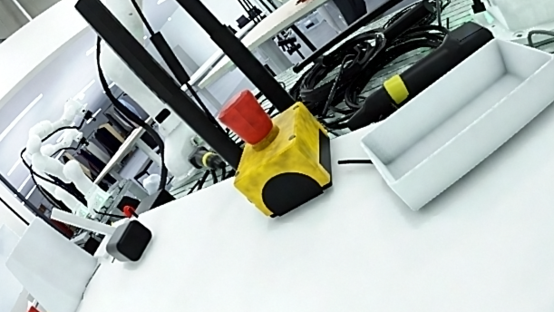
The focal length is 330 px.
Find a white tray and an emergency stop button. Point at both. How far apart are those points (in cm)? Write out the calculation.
White tray: at (505, 92), depth ≈ 19.3 cm
Emergency stop button: at (280, 149), depth ≈ 23.3 cm
Gap across the image ≈ 16.0 cm
Depth gap = 23.3 - 19.3 = 4.0 cm
Total distance = sqrt(gap across the image^2 + depth gap^2) = sqrt(16.0^2 + 4.0^2) = 16.5 cm
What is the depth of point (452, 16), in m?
0.496
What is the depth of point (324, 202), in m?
0.245
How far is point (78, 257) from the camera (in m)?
0.588
